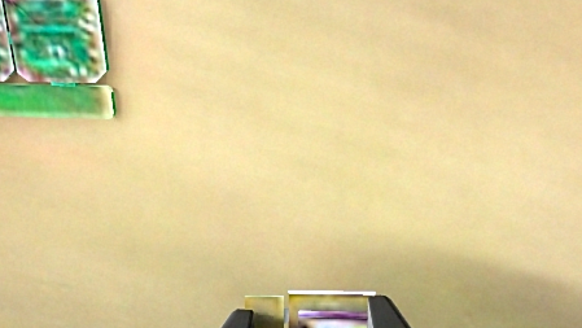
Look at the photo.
In this image, the depth of the surface at (233, 243) is roughly 6.3 inches.
Between the surface at (154, 310) and the surface at (498, 243), the one that comes first in depth is the surface at (498, 243).
Of the surface at (35, 267) and the surface at (581, 95), the camera is closer to the surface at (581, 95).
In the real scene, the surface at (498, 243) and the surface at (233, 243) are separated by 2.1 inches, point to point.
The estimated depth of the surface at (276, 219) from the camera is 6.1 inches.
